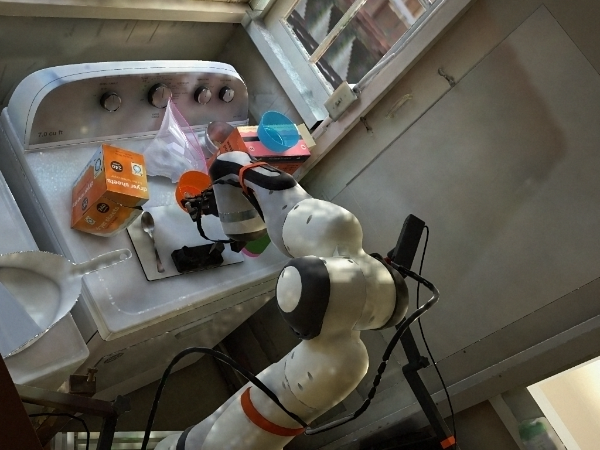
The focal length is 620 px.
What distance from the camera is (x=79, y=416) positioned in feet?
7.02

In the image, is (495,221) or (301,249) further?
(495,221)

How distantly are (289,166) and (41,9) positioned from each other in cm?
75.7

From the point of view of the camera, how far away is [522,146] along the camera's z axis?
61.63 inches

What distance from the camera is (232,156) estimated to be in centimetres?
121.7

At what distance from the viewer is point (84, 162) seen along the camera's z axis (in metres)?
1.58

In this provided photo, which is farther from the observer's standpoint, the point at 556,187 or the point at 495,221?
the point at 495,221

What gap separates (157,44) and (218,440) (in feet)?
4.51

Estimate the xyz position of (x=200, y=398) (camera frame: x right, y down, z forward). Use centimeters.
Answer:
(-39.1, 68.2, 242.9)

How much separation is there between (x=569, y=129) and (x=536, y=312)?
48.7 cm

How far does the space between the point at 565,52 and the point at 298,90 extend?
2.657ft

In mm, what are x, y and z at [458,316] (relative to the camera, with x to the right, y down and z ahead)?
(463, 268, 1802)

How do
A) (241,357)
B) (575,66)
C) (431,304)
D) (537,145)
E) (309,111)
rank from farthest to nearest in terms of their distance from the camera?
1. (241,357)
2. (309,111)
3. (537,145)
4. (575,66)
5. (431,304)

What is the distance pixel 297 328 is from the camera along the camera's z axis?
89.7 cm

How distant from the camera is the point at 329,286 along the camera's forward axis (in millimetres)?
874

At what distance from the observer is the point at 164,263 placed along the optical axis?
1545 millimetres

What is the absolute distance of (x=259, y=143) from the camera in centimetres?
165.6
